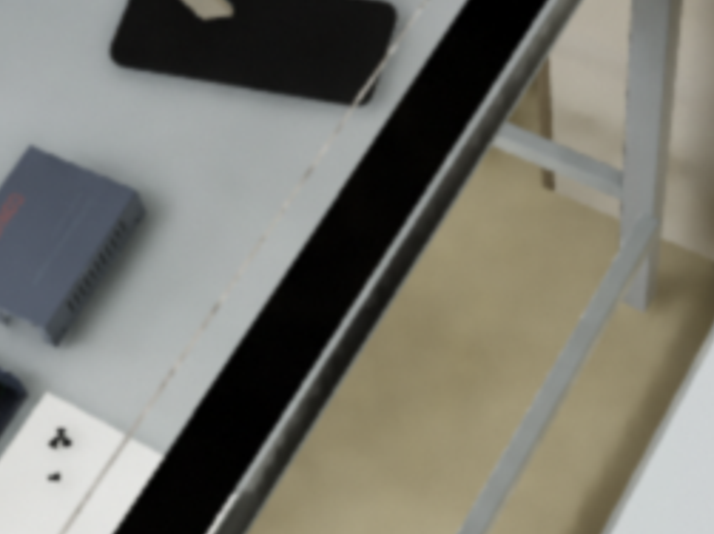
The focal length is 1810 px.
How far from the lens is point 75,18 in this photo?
3.664 feet

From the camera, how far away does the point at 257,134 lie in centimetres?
106.1

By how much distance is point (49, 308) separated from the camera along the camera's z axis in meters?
0.991

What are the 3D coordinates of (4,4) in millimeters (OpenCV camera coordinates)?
(-216, -161, 1128)

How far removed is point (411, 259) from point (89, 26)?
260mm

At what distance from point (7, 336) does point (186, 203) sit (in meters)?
0.125

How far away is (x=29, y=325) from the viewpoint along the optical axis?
1.017 meters

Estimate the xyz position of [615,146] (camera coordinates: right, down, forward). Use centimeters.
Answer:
(24.7, -11.6, 171.8)

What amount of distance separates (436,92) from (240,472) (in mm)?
205

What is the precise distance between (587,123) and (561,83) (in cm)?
5.6

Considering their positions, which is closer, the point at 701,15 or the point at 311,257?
the point at 311,257

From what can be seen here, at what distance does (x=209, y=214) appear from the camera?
1.038 metres

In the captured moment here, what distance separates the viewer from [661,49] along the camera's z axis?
4.570 ft

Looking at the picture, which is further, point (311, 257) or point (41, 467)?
point (41, 467)

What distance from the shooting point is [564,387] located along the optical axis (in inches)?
60.82

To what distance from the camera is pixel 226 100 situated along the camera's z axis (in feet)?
3.526

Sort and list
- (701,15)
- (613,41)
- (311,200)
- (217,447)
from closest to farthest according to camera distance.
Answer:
1. (217,447)
2. (311,200)
3. (701,15)
4. (613,41)

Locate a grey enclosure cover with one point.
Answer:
[41, 237]
